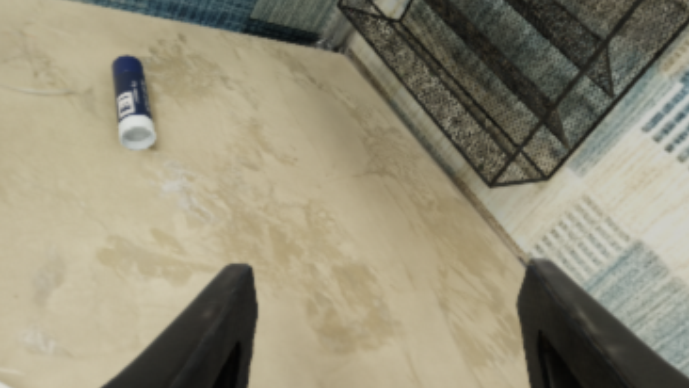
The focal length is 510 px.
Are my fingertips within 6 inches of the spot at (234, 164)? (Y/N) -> N
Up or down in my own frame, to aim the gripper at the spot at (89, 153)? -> down
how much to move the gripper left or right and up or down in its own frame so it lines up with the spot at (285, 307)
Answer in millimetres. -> 65 millimetres left and 207 millimetres down
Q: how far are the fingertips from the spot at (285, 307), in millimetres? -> ~277 millimetres
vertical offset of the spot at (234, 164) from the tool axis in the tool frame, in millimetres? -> 172 millimetres down
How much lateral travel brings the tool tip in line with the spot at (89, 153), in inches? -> 8.3 inches left
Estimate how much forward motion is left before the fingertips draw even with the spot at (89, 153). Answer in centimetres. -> ~24.0 centimetres
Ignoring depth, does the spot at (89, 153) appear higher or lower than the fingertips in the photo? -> higher
